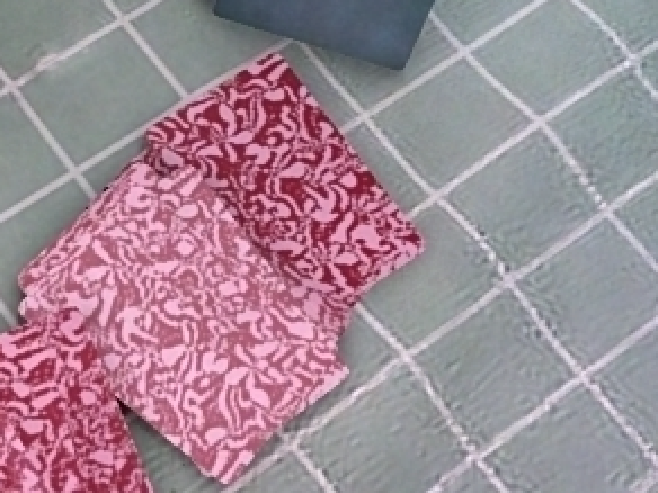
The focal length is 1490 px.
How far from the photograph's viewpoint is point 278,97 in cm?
51.1

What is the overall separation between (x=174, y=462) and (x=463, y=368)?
9.8cm

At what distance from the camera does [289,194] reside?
1.638ft

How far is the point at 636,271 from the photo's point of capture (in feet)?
1.693

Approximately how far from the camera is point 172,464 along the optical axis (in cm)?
46.1

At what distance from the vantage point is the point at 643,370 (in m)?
0.504

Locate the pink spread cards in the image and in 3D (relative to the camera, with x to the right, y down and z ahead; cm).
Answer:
[57,440], at (-8.2, 5.9, 44.8)

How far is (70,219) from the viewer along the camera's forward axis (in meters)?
0.488

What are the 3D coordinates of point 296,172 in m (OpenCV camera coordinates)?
(-0.011, -0.025, 0.503)

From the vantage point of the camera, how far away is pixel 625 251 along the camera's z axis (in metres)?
0.518

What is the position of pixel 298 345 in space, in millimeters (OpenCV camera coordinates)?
(-10, 31, 473)

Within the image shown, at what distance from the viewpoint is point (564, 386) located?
497mm
